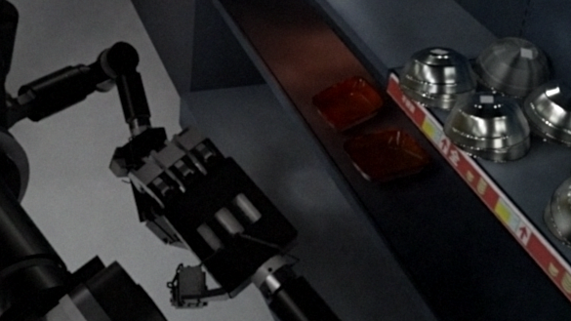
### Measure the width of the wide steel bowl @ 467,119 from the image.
~0.14 meters

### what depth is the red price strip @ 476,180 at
~1.64 meters

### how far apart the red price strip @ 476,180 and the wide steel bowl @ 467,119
~0.11 meters

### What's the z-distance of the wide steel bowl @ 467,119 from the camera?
~1.68 meters

